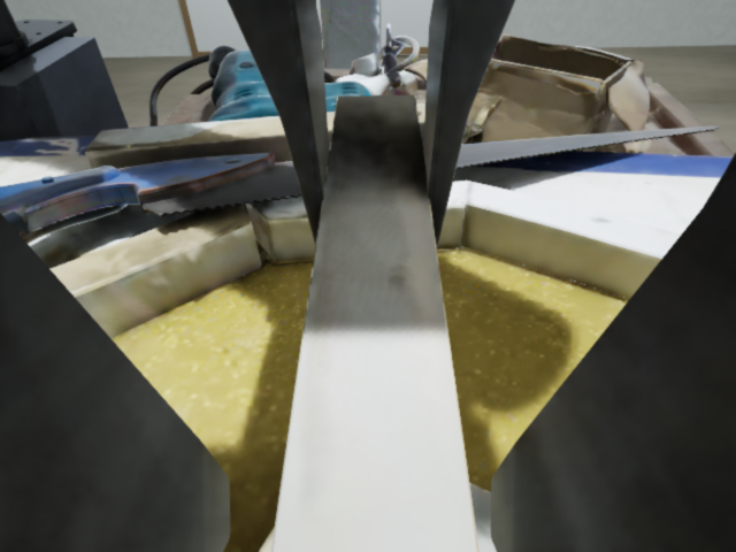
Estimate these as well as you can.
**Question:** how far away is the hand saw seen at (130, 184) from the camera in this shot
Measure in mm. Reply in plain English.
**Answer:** Looking through the camera, the hand saw seen at (130, 184) is about 239 mm away.

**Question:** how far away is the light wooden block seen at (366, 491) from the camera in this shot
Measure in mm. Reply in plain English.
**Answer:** Looking through the camera, the light wooden block seen at (366, 491) is about 65 mm away.

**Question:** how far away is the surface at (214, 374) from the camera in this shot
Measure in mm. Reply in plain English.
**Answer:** Looking through the camera, the surface at (214, 374) is about 189 mm away.

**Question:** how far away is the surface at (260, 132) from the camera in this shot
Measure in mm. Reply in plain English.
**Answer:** Looking through the camera, the surface at (260, 132) is about 298 mm away.

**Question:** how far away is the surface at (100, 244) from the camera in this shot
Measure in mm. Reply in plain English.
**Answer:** Looking through the camera, the surface at (100, 244) is about 256 mm away.

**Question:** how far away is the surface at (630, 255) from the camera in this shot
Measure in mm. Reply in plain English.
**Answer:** Looking through the camera, the surface at (630, 255) is about 204 mm away.

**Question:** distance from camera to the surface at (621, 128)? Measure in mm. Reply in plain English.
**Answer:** Measured from the camera, the surface at (621, 128) is 489 mm away.

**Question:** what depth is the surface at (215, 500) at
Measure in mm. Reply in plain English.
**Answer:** In this image, the depth of the surface at (215, 500) is roughly 81 mm.

